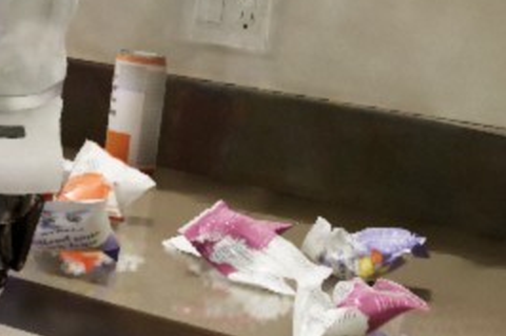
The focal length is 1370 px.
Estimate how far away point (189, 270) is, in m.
1.106
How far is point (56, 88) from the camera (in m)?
0.839
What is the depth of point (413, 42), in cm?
147.9
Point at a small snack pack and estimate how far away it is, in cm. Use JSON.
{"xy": [354, 251], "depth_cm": 111.6}
